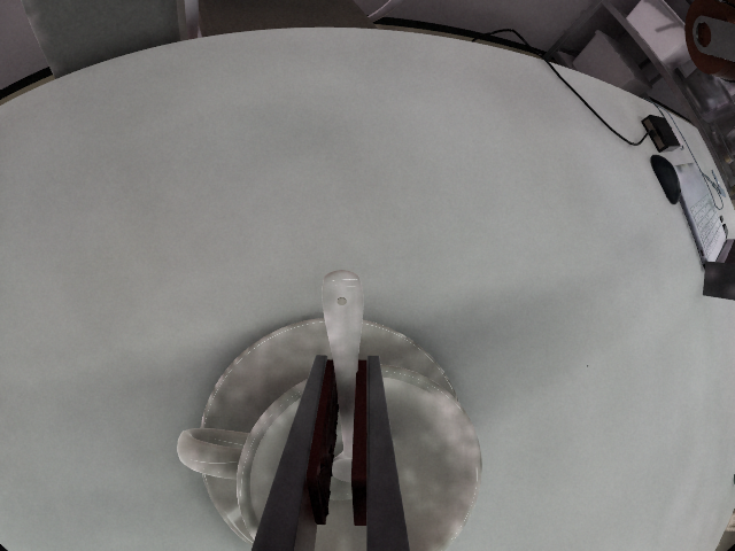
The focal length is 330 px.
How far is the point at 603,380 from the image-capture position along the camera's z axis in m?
0.250

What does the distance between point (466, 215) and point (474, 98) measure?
146mm

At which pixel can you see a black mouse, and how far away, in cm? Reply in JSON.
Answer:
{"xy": [664, 167], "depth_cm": 39.9}

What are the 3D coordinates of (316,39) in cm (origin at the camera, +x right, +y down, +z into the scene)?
(-4.8, -22.2, 25.7)

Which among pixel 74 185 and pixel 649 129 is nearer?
pixel 74 185

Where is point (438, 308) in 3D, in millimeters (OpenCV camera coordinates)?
(47, 22, 218)

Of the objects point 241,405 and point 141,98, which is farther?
point 141,98

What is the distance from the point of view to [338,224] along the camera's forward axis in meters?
0.213

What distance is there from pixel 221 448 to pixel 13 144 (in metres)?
0.302

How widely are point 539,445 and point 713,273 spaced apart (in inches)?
7.09

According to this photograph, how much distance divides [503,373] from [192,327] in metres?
0.207

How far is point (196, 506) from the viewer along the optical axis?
5.56 inches

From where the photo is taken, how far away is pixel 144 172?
0.182 meters

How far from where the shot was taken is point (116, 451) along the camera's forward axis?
0.444 feet

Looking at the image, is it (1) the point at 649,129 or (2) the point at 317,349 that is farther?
(1) the point at 649,129

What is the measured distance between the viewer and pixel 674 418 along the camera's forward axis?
28.2cm

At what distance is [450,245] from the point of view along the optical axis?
23.4cm

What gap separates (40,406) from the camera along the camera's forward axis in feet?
0.405
